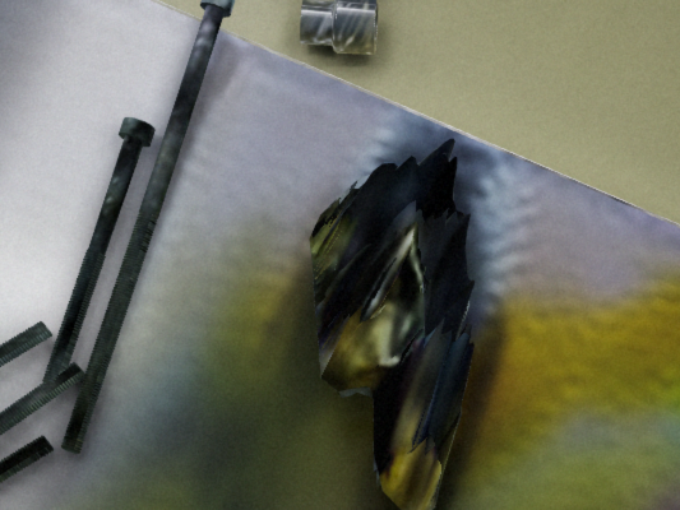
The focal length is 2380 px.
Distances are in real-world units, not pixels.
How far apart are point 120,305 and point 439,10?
0.573ft

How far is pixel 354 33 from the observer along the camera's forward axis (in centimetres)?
82.7

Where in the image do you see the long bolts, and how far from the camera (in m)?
(209, 24), 0.782 m

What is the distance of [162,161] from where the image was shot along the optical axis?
769mm

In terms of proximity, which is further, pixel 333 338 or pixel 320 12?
pixel 320 12

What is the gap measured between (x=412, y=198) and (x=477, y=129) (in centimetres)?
9.5

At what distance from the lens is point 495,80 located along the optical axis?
0.839 metres

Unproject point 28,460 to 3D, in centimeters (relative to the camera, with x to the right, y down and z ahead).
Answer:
(-9.7, 6.4, 73.9)

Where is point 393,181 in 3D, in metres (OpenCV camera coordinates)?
(0.017, -0.023, 0.746)

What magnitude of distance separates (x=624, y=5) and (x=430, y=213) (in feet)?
0.480

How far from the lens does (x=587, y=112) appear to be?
834mm

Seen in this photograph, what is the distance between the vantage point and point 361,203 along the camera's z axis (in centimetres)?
74.7

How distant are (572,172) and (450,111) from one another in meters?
0.048

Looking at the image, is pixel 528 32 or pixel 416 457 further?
pixel 528 32

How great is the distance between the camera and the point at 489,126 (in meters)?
0.834

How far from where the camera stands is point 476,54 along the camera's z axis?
843mm

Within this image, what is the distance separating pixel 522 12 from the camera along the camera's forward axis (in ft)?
2.781
